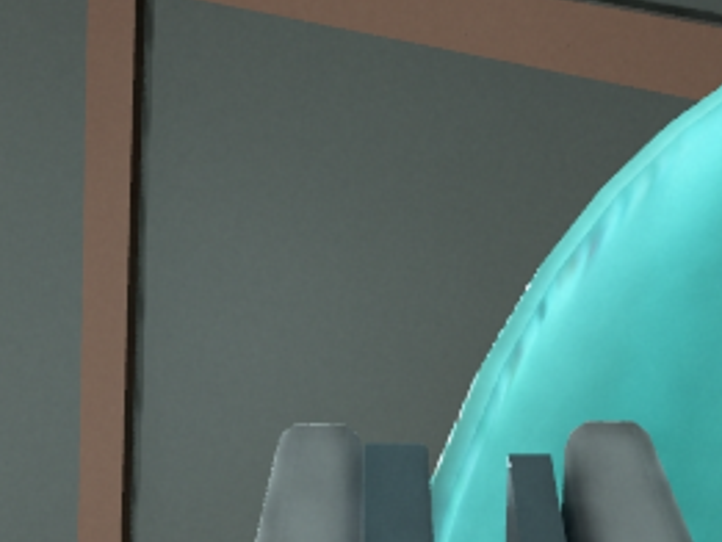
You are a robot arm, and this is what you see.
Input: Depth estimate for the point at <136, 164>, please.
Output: 33.3 inches from the camera.
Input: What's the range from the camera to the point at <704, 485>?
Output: About 6.4 inches.
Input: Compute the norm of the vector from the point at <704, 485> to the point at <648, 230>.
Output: The distance is about 1.7 inches.
